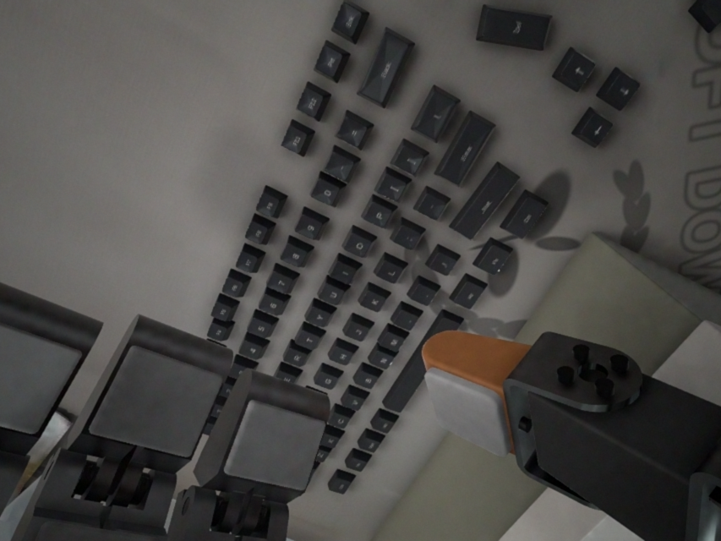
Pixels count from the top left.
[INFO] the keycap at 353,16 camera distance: 22.8 cm
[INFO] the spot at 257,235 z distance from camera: 28.3 cm
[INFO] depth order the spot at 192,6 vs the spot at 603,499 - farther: the spot at 192,6
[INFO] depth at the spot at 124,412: 11.9 cm
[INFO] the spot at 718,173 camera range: 26.0 cm
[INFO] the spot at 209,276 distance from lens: 30.5 cm
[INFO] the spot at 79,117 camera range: 26.4 cm
